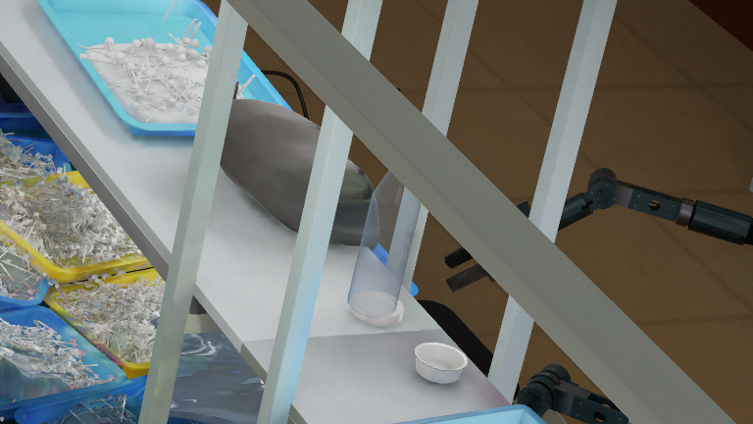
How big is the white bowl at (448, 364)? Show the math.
True span ≈ 6.6 cm
Opposite edges: (415, 363), (466, 363)
Apparent span = 466 - 415 = 51 px
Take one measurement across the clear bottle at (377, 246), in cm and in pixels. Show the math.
True span ≈ 6.5 cm
Opposite edges: (360, 242), (408, 254)
Apparent span = sqrt((408 - 360)^2 + (254 - 242)^2) = 49 px
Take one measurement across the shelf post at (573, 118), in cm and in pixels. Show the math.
True span ≈ 3.9 cm
Opposite edges: (555, 113), (585, 121)
Apparent span = sqrt((585 - 555)^2 + (121 - 113)^2) = 31 px
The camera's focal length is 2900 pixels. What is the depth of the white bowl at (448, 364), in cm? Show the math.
Distance = focal length * true span / apparent span = 2900 * 6.6 / 51 = 375.3 cm
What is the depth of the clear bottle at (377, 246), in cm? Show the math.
Distance = focal length * true span / apparent span = 2900 * 6.5 / 49 = 384.7 cm
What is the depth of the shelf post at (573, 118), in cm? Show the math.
Distance = focal length * true span / apparent span = 2900 * 3.9 / 31 = 364.8 cm
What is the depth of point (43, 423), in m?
4.287
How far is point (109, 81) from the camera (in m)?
4.315
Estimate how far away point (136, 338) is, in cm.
451.3
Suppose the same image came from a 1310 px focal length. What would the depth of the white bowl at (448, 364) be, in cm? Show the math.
Distance = focal length * true span / apparent span = 1310 * 6.6 / 51 = 169.5 cm
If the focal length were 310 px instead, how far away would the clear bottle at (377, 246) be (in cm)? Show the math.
Distance = focal length * true span / apparent span = 310 * 6.5 / 49 = 41.1 cm
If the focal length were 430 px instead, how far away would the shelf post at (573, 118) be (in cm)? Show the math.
Distance = focal length * true span / apparent span = 430 * 3.9 / 31 = 54.1 cm
